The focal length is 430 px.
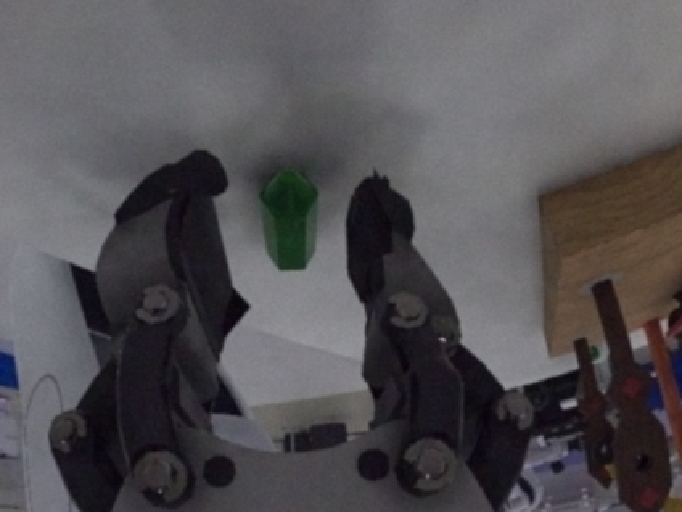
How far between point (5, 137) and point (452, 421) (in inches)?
5.32

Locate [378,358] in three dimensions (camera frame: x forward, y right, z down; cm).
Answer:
(9.7, 0.9, 2.3)

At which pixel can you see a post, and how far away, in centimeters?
(649,433), 14.1 centimeters

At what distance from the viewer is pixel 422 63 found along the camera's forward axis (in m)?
0.099

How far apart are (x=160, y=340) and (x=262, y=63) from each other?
66 millimetres

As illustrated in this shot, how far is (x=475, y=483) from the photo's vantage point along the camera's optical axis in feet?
0.214

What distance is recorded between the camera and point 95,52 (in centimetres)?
8.0

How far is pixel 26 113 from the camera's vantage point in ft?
0.296

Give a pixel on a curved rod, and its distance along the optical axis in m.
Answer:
(674,507), 0.136 m

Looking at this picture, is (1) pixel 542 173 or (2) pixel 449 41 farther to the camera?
(1) pixel 542 173

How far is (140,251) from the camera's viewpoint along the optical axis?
80mm

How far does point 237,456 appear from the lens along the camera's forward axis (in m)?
0.066

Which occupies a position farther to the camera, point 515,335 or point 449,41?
point 515,335

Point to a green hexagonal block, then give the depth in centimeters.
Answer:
[287,231], 13.1 centimeters

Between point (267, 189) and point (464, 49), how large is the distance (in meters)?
0.068

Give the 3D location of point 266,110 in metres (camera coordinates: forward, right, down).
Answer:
(0.107, -0.019, -0.038)

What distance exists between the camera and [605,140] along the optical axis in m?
0.132

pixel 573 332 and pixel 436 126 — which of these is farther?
pixel 573 332

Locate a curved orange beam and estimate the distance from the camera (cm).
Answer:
(674, 412), 24.7 cm

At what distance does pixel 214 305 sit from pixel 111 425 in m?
0.044

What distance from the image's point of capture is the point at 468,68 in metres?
0.101
